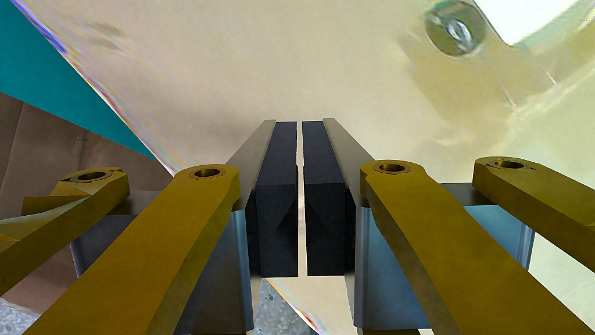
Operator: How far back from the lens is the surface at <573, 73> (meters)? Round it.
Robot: Approx. 0.19 m.
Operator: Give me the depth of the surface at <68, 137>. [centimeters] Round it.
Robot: Approx. 110 cm.
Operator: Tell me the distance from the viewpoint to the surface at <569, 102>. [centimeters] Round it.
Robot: Approx. 19 cm.
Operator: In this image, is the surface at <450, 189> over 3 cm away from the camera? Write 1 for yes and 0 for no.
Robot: 1
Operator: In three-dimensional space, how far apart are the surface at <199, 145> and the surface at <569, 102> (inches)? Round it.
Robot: Approx. 8 in.
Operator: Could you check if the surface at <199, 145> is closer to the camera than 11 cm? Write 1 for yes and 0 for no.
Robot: 0
